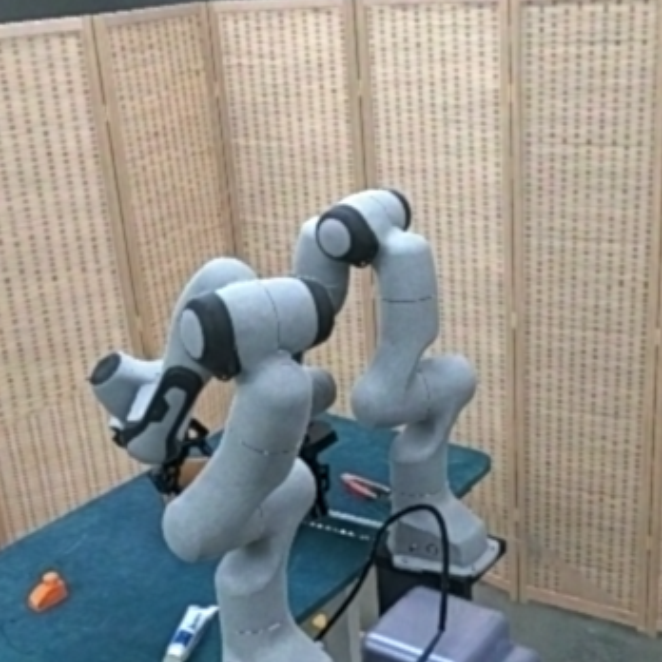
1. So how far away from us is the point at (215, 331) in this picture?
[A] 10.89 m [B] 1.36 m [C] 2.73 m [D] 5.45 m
B
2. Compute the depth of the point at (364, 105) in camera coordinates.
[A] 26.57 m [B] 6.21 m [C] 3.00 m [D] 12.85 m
C
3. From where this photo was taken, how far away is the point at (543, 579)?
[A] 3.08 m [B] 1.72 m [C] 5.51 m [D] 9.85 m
A
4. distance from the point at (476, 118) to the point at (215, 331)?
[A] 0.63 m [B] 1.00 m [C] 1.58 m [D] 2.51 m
C
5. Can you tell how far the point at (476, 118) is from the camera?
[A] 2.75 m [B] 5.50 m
A
